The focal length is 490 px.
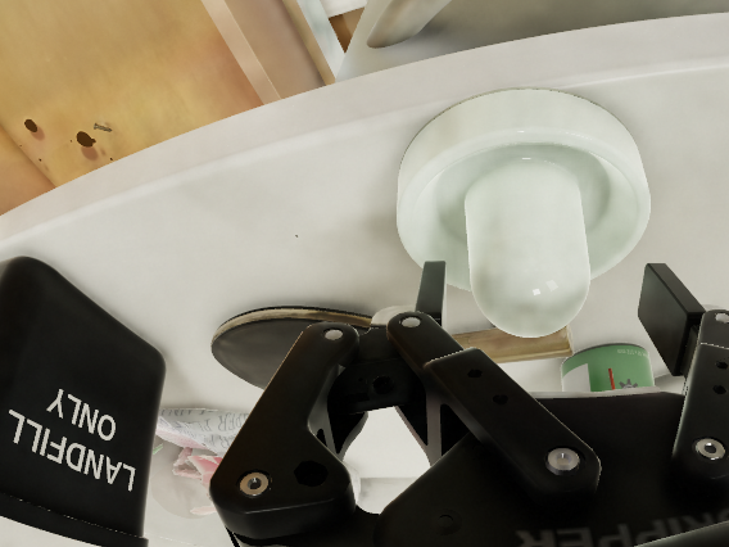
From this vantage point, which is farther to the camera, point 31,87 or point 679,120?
point 31,87

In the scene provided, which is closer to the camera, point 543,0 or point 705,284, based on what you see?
point 543,0

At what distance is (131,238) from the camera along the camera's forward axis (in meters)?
0.260

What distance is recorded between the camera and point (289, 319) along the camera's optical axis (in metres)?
0.284

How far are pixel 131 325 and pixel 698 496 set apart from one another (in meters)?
0.380

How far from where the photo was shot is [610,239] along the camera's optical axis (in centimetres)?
18.7

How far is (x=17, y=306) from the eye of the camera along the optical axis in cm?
26.8

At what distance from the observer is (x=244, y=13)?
232 mm

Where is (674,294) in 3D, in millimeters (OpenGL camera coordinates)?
(88, -7, -122)

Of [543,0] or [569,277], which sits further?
[543,0]

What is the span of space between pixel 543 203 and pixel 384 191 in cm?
7.2

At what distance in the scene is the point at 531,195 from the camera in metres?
0.160

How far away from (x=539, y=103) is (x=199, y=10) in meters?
0.278

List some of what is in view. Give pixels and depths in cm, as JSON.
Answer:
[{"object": "black landfill bin", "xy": [49, 361], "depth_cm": 28.0}]

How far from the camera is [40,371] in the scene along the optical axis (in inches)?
10.68

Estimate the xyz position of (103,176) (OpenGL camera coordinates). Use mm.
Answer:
(-155, 52, -259)

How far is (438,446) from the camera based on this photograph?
4.01 inches

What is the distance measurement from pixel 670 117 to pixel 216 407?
49.2 cm
